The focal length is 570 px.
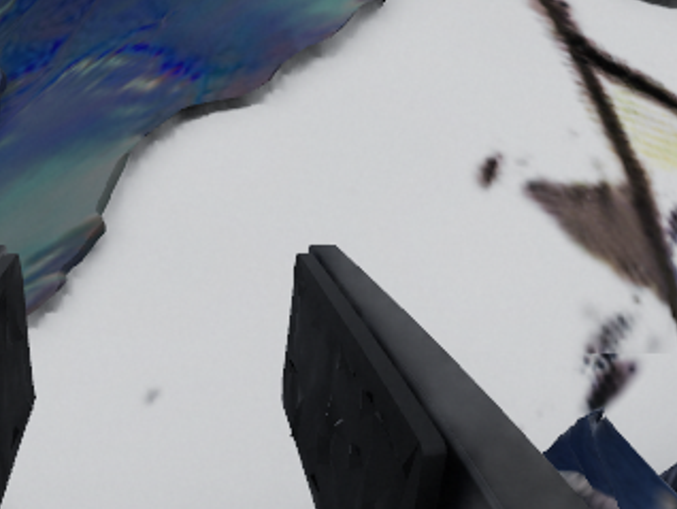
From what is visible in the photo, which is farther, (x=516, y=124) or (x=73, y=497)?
(x=516, y=124)

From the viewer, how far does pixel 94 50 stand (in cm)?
36.7

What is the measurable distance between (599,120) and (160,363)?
1.146 feet

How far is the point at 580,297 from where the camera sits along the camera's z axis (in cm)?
31.8

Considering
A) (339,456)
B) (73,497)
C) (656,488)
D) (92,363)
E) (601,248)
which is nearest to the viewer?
(339,456)

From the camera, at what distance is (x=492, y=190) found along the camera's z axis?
35.4 centimetres

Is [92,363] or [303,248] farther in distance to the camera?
[303,248]

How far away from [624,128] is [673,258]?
108 millimetres

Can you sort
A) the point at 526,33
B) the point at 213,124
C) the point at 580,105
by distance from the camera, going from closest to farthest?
the point at 213,124, the point at 580,105, the point at 526,33

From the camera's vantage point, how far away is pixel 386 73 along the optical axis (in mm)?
408

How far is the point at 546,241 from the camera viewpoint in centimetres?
33.6

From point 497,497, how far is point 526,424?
269 mm

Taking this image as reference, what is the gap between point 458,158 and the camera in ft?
1.202

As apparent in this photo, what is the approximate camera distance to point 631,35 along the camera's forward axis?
46.2 centimetres

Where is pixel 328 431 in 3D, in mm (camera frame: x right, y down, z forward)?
(-1, 19, 60)

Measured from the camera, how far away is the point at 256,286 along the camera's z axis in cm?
31.0

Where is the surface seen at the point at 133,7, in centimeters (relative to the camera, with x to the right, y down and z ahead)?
(-14.2, -18.9, 38.4)

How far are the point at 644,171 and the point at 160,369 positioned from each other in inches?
13.73

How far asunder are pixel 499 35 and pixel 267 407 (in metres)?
0.349

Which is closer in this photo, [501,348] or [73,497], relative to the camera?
[73,497]

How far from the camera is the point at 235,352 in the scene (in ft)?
0.949

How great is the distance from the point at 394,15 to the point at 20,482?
0.430 m

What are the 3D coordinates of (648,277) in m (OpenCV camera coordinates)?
(0.197, 0.010, 0.328)
